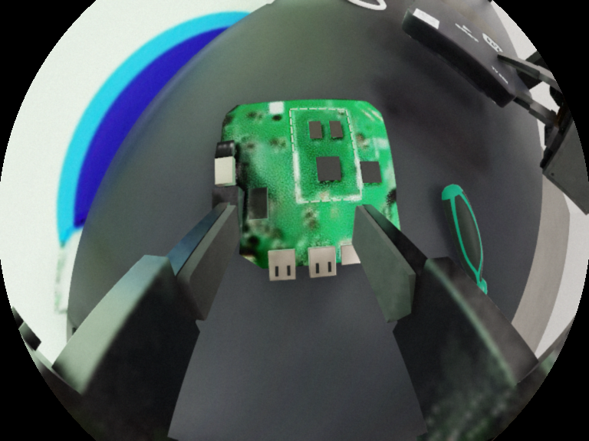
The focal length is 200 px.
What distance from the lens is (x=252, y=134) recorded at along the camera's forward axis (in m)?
0.110

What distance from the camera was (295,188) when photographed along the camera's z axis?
0.108 m

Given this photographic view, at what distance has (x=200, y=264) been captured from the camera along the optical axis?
42 mm

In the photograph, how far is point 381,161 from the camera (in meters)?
0.110

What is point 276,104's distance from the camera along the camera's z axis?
111mm

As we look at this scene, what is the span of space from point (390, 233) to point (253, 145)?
0.089 m

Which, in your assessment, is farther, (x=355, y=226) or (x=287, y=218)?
(x=287, y=218)

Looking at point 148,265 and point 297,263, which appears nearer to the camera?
point 148,265

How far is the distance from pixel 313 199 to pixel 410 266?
7.4cm

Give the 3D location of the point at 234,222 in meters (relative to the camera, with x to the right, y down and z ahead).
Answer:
(-0.022, 0.001, 0.071)

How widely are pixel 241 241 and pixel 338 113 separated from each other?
9.5cm

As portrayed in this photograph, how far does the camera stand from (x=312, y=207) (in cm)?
10.8

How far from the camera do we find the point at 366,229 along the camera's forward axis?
0.062 metres

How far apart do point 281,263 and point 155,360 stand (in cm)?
7.7

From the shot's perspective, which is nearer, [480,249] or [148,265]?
[148,265]

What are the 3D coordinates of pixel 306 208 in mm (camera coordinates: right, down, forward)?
(6, -6, 108)

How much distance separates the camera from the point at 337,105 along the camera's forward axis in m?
0.112
